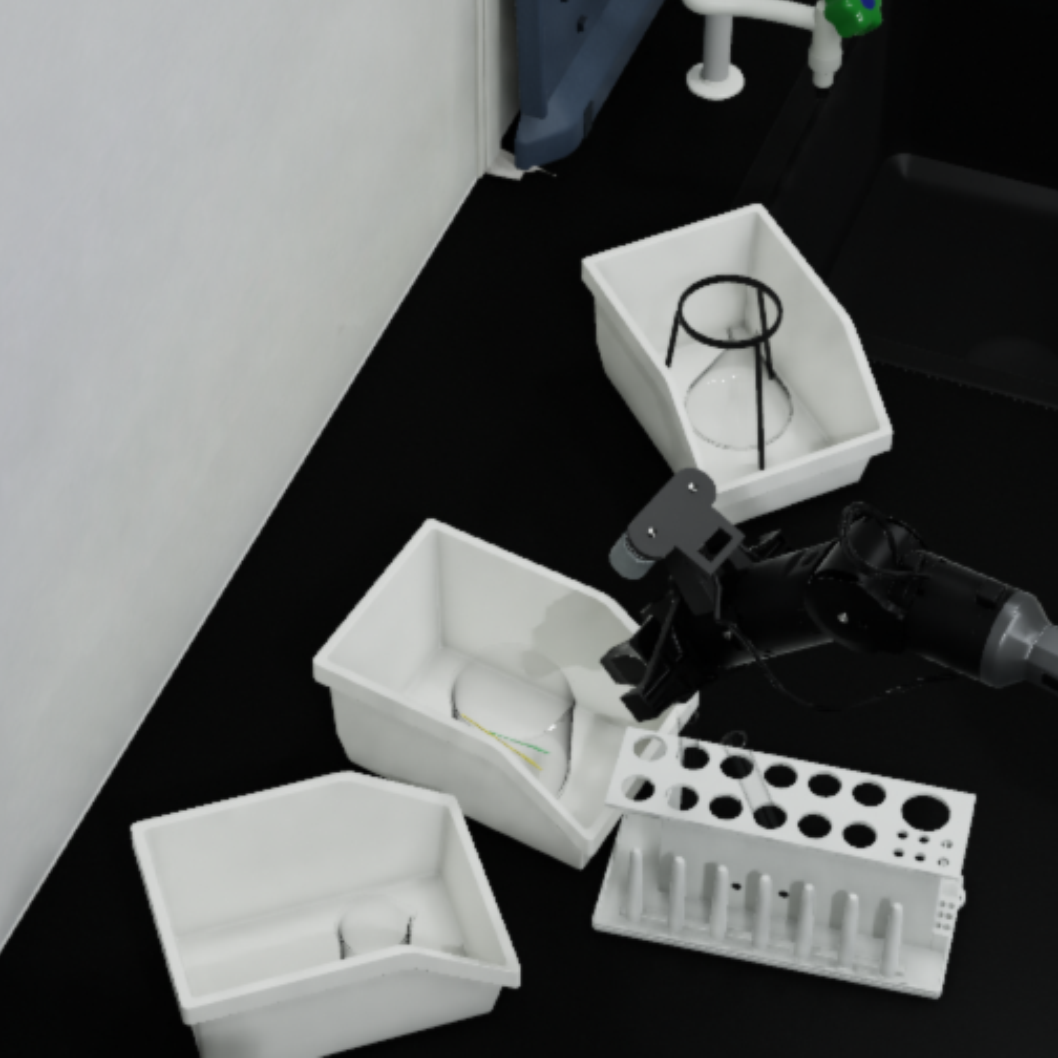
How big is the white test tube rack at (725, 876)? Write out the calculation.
True size ≈ 24.0 cm
Edge pixels: (619, 829), (965, 898)
Size in the image = √((965 − 619)² + (898 − 829)²) = 353 px
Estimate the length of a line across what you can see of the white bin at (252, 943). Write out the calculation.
True size ≈ 17.6 cm
Edge pixels: (293, 783), (363, 1044)
Size in the image = √((363 − 293)² + (1044 − 783)²) = 270 px
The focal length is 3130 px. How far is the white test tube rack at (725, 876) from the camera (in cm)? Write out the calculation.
Depth = focal length × true size / size in the image = 3130 × 24.0 / 353 = 212.8 cm
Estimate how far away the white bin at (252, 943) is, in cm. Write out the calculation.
Depth = focal length × true size / size in the image = 3130 × 17.6 / 270 = 204.0 cm
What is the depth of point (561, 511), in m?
2.40
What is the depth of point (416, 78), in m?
2.46
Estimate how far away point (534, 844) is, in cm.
216.5
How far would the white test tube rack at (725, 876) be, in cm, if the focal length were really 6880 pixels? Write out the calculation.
Depth = focal length × true size / size in the image = 6880 × 24.0 / 353 = 467.8 cm
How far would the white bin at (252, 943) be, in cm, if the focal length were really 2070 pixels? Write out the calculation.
Depth = focal length × true size / size in the image = 2070 × 17.6 / 270 = 134.9 cm
